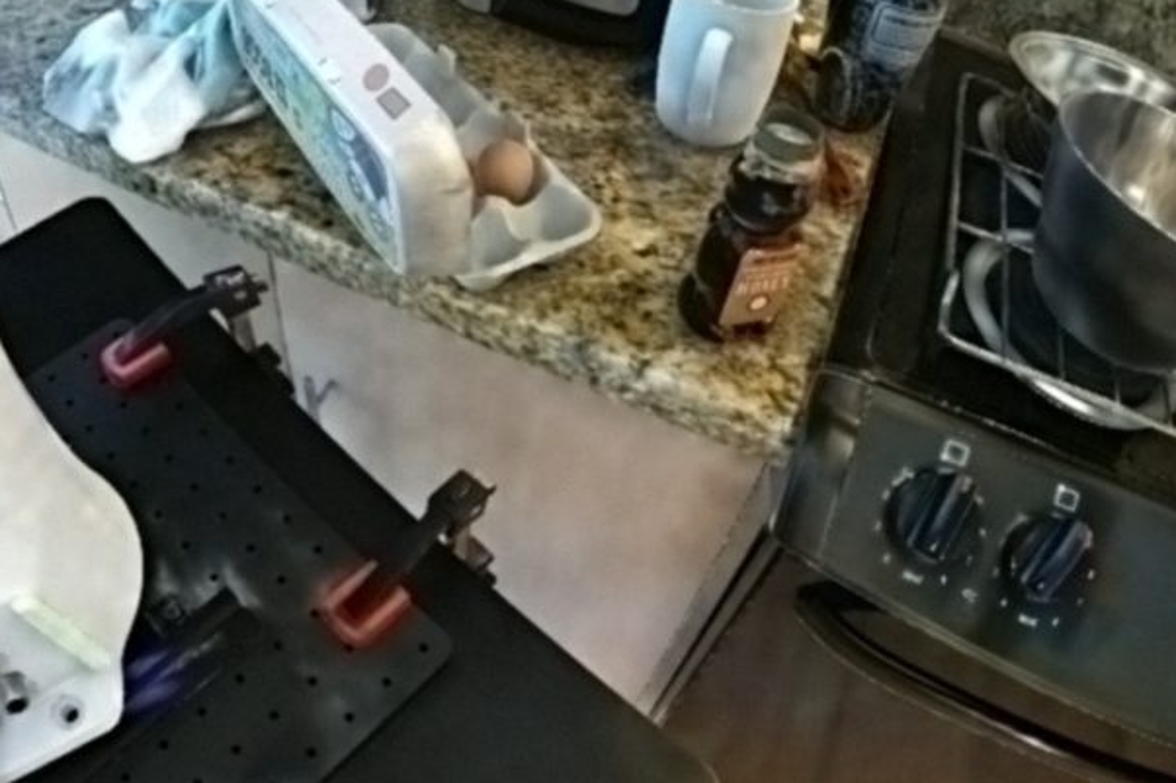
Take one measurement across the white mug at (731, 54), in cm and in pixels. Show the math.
Real size ≈ 8.8 cm
Opposite edges: (662, 37), (779, 66)
Size in pixels = √((779 - 662)² + (66 - 37)²) = 121 px
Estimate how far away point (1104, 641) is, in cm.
45.2
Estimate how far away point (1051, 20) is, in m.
0.84
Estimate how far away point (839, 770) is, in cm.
75.0
